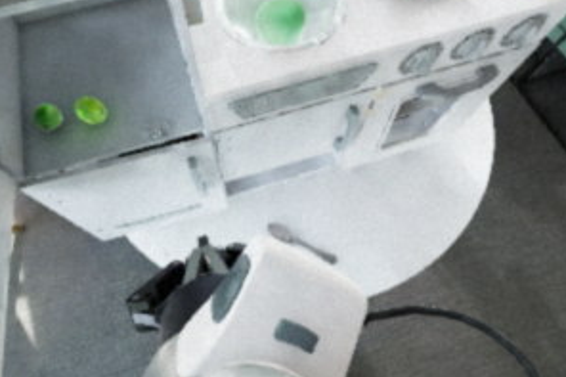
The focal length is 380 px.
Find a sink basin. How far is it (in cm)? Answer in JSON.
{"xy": [238, 0], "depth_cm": 52.1}
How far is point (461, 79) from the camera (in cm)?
57.6
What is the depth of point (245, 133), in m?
0.530
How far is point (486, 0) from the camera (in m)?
0.467
